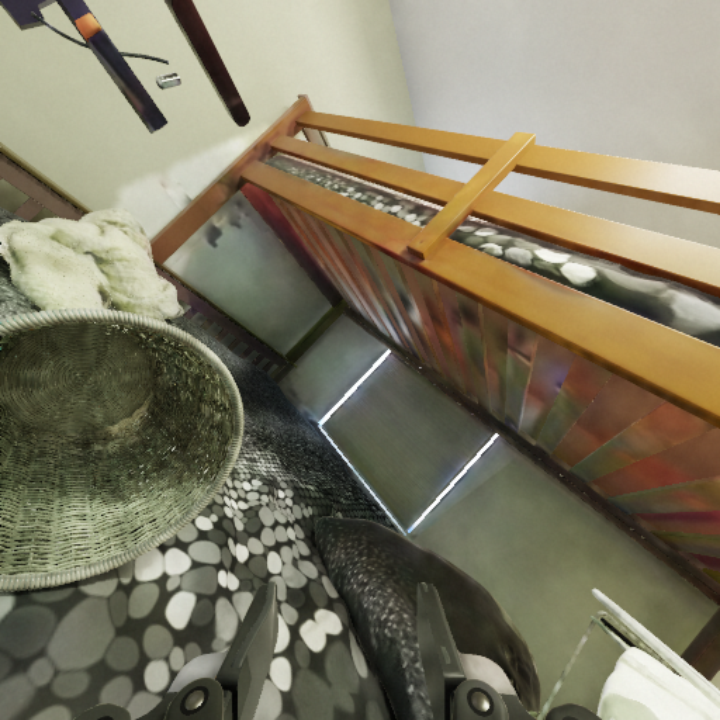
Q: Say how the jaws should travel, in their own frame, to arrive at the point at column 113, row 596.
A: 266 millimeters to the left, 160 millimeters down, 221 millimeters forward
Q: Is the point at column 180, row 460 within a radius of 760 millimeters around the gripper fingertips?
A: yes
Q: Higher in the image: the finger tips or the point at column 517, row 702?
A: the finger tips
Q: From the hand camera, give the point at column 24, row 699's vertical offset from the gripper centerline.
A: 165 millimeters down
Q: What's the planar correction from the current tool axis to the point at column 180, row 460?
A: 255 millimeters to the left, 43 millimeters down
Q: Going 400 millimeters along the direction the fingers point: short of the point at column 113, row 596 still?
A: no
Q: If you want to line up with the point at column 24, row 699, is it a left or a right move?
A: left
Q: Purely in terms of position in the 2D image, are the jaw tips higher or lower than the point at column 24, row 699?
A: higher
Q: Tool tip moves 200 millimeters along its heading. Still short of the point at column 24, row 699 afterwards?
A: no
